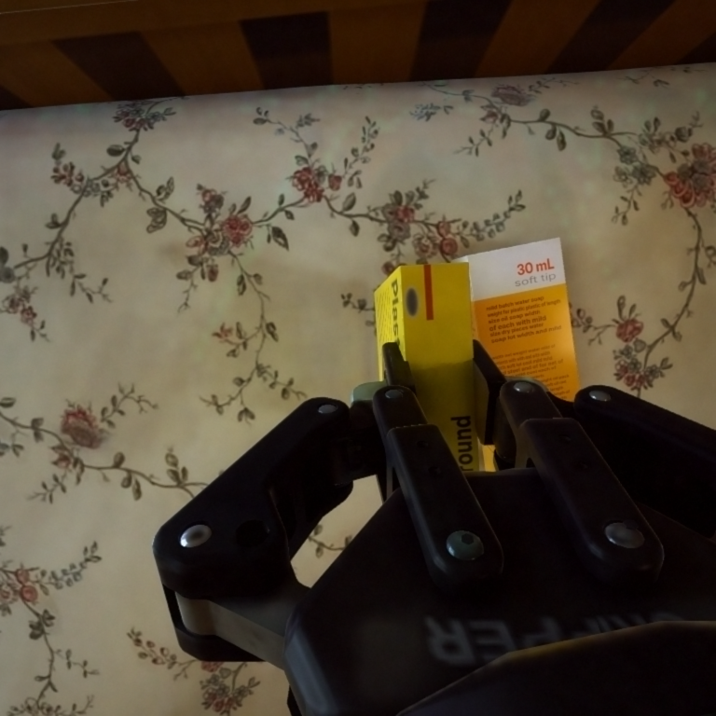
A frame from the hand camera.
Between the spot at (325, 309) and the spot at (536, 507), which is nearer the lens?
The spot at (536, 507).

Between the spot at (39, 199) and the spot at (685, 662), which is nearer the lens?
The spot at (685, 662).

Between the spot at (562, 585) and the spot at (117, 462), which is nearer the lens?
The spot at (562, 585).

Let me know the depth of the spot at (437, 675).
Around 6.2 cm.

